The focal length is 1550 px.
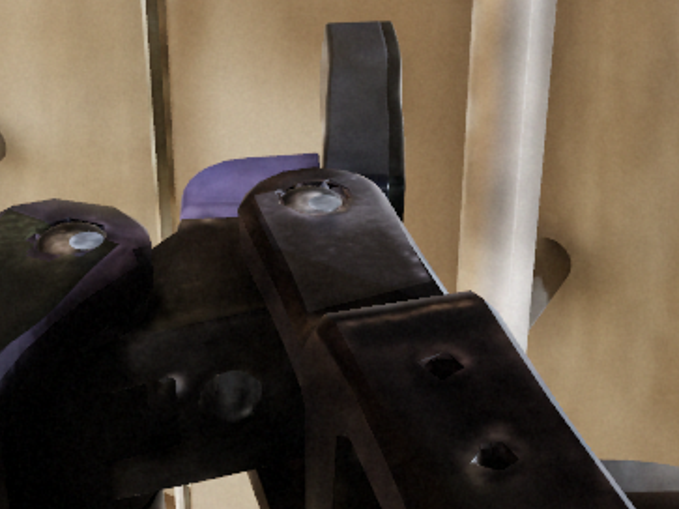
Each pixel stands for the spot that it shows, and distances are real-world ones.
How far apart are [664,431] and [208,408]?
6.92 inches

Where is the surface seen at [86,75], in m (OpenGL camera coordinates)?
(-0.051, 0.036, -0.310)

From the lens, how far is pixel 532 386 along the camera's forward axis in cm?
9.2

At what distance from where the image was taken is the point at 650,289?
0.883 feet

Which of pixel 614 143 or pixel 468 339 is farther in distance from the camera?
pixel 614 143

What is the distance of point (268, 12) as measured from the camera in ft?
0.912

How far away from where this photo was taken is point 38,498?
4.75 inches

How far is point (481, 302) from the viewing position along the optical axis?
0.100m

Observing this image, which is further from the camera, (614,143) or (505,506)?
(614,143)

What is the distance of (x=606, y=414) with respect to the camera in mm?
286

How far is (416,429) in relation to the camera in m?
0.089

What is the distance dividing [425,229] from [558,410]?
0.640ft

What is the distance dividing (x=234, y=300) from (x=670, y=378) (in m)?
0.173

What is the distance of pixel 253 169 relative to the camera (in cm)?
13.6

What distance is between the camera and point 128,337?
11.3 cm

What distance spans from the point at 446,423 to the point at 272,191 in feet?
0.119

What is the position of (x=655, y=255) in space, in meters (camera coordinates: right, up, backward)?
(0.054, 0.000, -0.265)

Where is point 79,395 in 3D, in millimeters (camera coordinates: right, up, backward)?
(-19, -10, -114)

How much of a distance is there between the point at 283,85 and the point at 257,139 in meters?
0.014

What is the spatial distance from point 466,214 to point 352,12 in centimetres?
4.9
